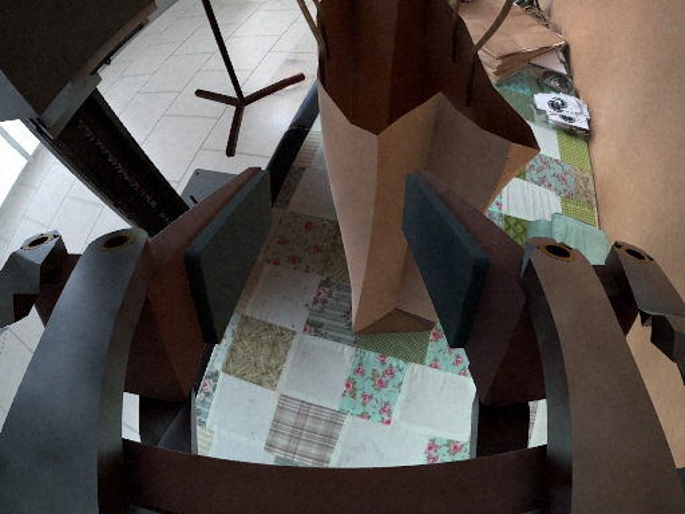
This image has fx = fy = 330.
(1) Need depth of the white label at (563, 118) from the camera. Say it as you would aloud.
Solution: five hundred thirty-one millimetres
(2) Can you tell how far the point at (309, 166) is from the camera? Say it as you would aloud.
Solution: five hundred thirty-nine millimetres
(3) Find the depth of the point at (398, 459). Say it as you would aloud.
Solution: three hundred fifty-seven millimetres
